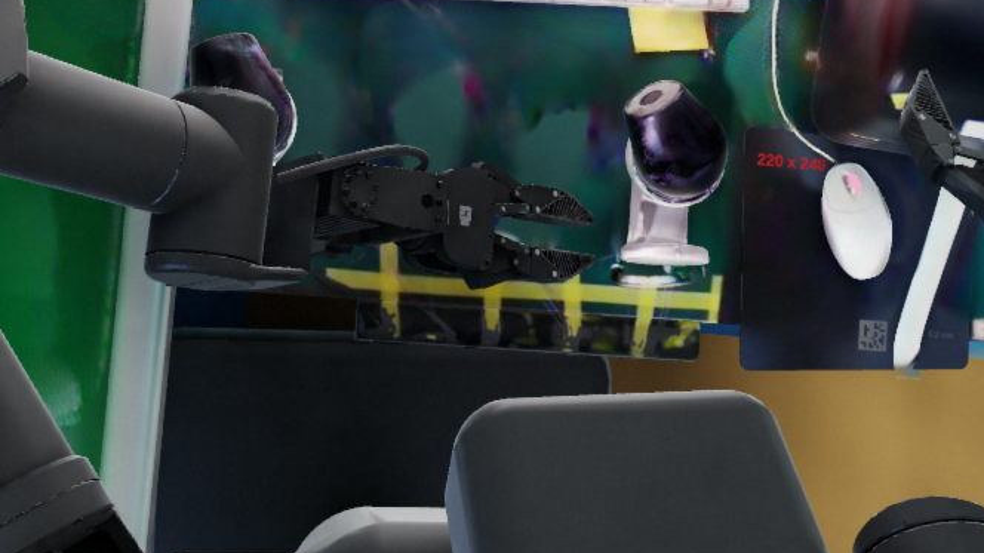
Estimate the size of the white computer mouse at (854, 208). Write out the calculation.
True size ≈ 10.9 cm
Edges: (845, 163), (868, 278)
Size in pixels = √((868 − 845)² + (278 − 163)²) = 117 px
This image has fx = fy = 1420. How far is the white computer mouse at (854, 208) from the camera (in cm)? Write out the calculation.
Distance = focal length × true size / size in pixels = 1420 × 10.9 / 117 = 132.3 cm
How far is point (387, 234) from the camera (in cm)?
105.3
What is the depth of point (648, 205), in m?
1.258
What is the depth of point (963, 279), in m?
1.357
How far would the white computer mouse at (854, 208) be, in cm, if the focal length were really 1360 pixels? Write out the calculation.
Distance = focal length × true size / size in pixels = 1360 × 10.9 / 117 = 126.7 cm
